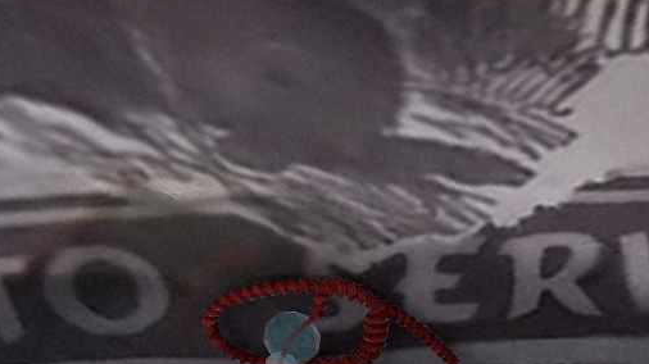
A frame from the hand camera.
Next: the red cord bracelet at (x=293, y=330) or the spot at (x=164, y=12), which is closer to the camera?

the spot at (x=164, y=12)

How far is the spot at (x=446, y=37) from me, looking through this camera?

8.4 centimetres

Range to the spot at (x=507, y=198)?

10.4 centimetres

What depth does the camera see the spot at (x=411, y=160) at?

10.0 centimetres

